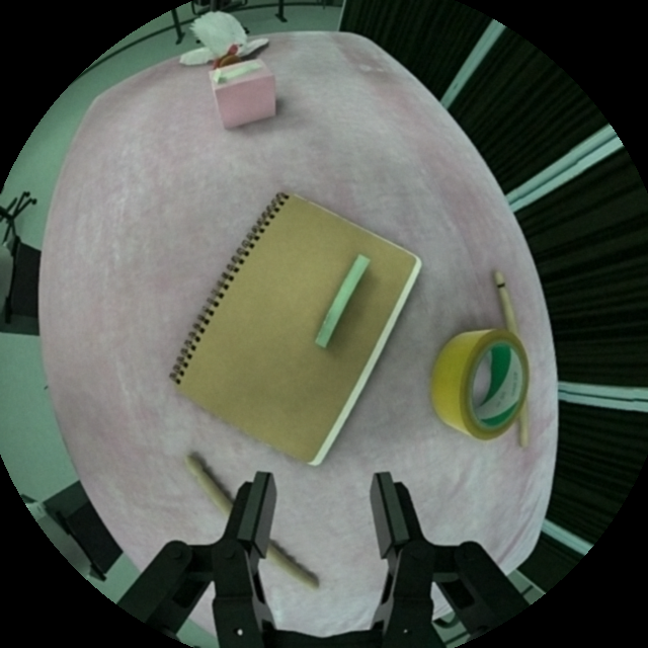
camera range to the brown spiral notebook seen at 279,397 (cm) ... 18.8
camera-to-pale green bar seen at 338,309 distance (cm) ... 17.7
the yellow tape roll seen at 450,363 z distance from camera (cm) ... 19.3
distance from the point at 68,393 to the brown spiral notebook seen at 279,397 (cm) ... 27.7
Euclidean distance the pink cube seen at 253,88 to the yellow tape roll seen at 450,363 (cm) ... 35.7
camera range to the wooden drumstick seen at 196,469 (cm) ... 17.0
